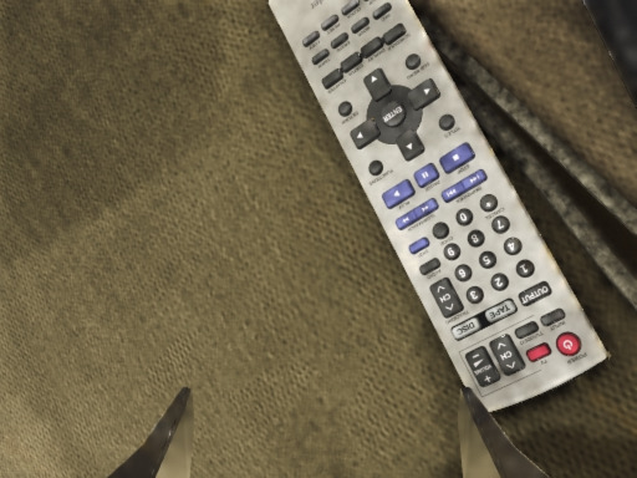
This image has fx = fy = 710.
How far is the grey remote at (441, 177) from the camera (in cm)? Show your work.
Physical size ≈ 5.0 cm
Endpoints: (377, 215), (492, 149)
Apparent size = sqrt((492 - 377)^2 + (215 - 149)^2) = 133 px
Depth = focal length * physical size / apparent size = 710 * 5.0 / 133 = 26.7 cm
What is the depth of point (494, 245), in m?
0.254
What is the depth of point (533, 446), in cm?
25.6
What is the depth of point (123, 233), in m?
0.359
